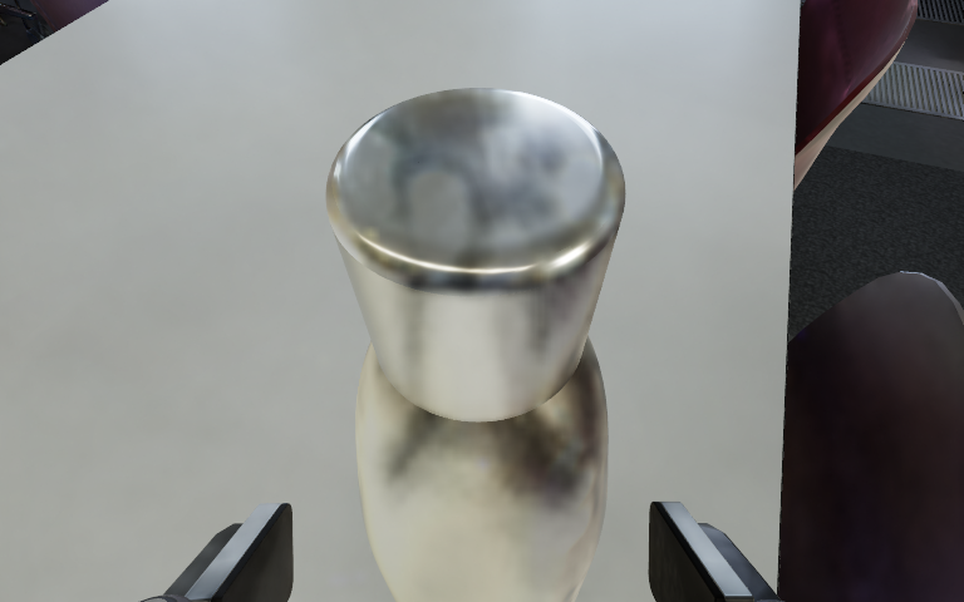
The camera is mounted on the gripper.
Gripper tips nearest to the point at (846, 474) or the point at (104, 385)?
(a) the point at (104, 385) (b) the point at (846, 474)
a
distance left right from fingers to the point at (37, 459)?
(a) left by 23.9 centimetres (b) right by 23.9 centimetres
a
How far forward of the tool tip is the point at (37, 459), along the tool axis?
(a) 36.8 centimetres (b) 17.0 centimetres
b
